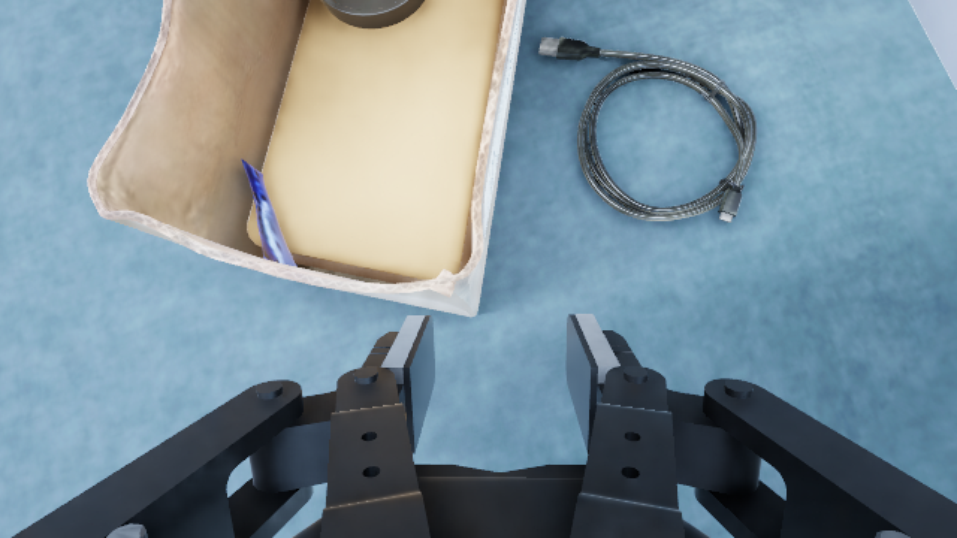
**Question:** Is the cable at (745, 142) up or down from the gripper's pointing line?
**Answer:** Up

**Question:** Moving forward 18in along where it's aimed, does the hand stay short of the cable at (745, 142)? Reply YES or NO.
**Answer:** NO

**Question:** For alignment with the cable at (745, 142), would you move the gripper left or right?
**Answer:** Right

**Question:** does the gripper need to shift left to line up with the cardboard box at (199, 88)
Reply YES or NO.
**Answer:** YES

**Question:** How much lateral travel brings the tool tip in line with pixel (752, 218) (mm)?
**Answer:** Right by 165mm

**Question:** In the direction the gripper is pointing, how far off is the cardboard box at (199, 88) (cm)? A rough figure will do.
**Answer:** ~11cm

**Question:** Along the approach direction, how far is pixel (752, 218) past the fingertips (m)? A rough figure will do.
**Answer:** ~0.21m

